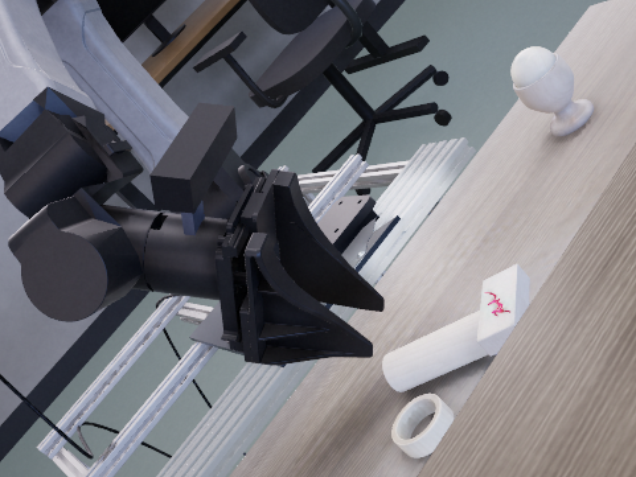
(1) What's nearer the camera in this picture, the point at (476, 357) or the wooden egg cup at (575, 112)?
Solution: The closer one is the point at (476, 357).
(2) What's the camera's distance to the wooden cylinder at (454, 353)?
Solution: Maybe 0.614 metres.
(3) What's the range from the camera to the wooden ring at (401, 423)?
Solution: Somewhere near 0.612 metres.
